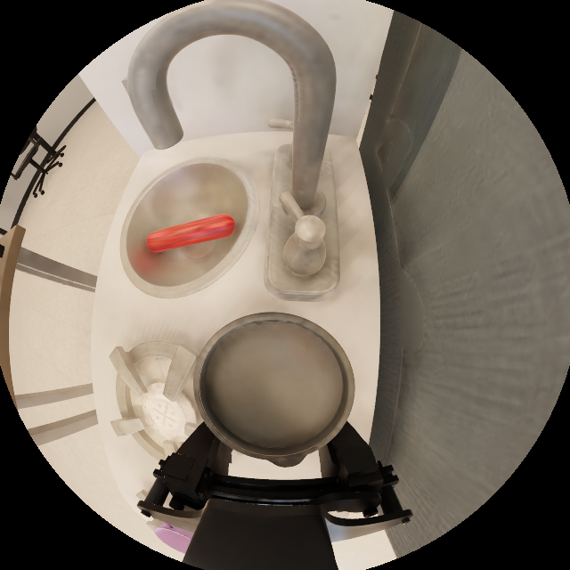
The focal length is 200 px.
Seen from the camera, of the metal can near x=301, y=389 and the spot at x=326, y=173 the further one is the spot at x=326, y=173.
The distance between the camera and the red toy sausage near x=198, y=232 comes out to 0.186 metres.
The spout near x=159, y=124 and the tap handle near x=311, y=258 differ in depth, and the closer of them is the spout.
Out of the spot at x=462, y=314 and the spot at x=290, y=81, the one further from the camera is the spot at x=290, y=81.
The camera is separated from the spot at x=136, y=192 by 0.185 metres.
